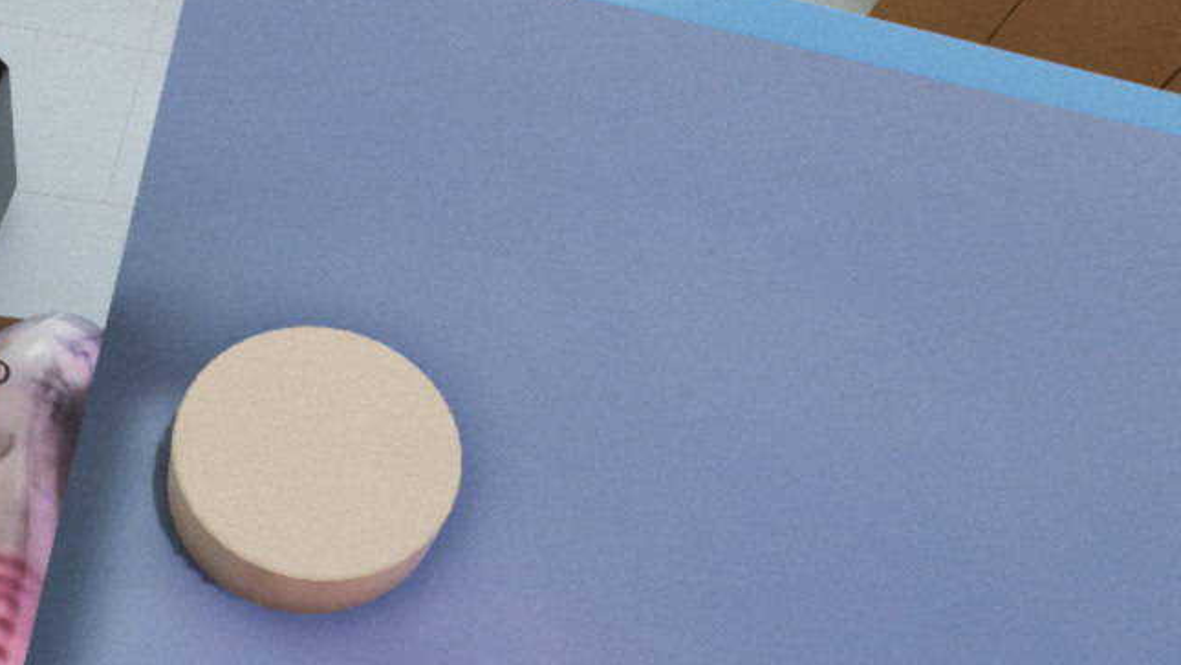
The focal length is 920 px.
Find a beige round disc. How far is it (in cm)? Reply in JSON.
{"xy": [337, 442], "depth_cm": 14.0}
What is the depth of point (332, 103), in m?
0.215
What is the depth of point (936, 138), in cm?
29.3
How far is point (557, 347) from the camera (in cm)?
18.3
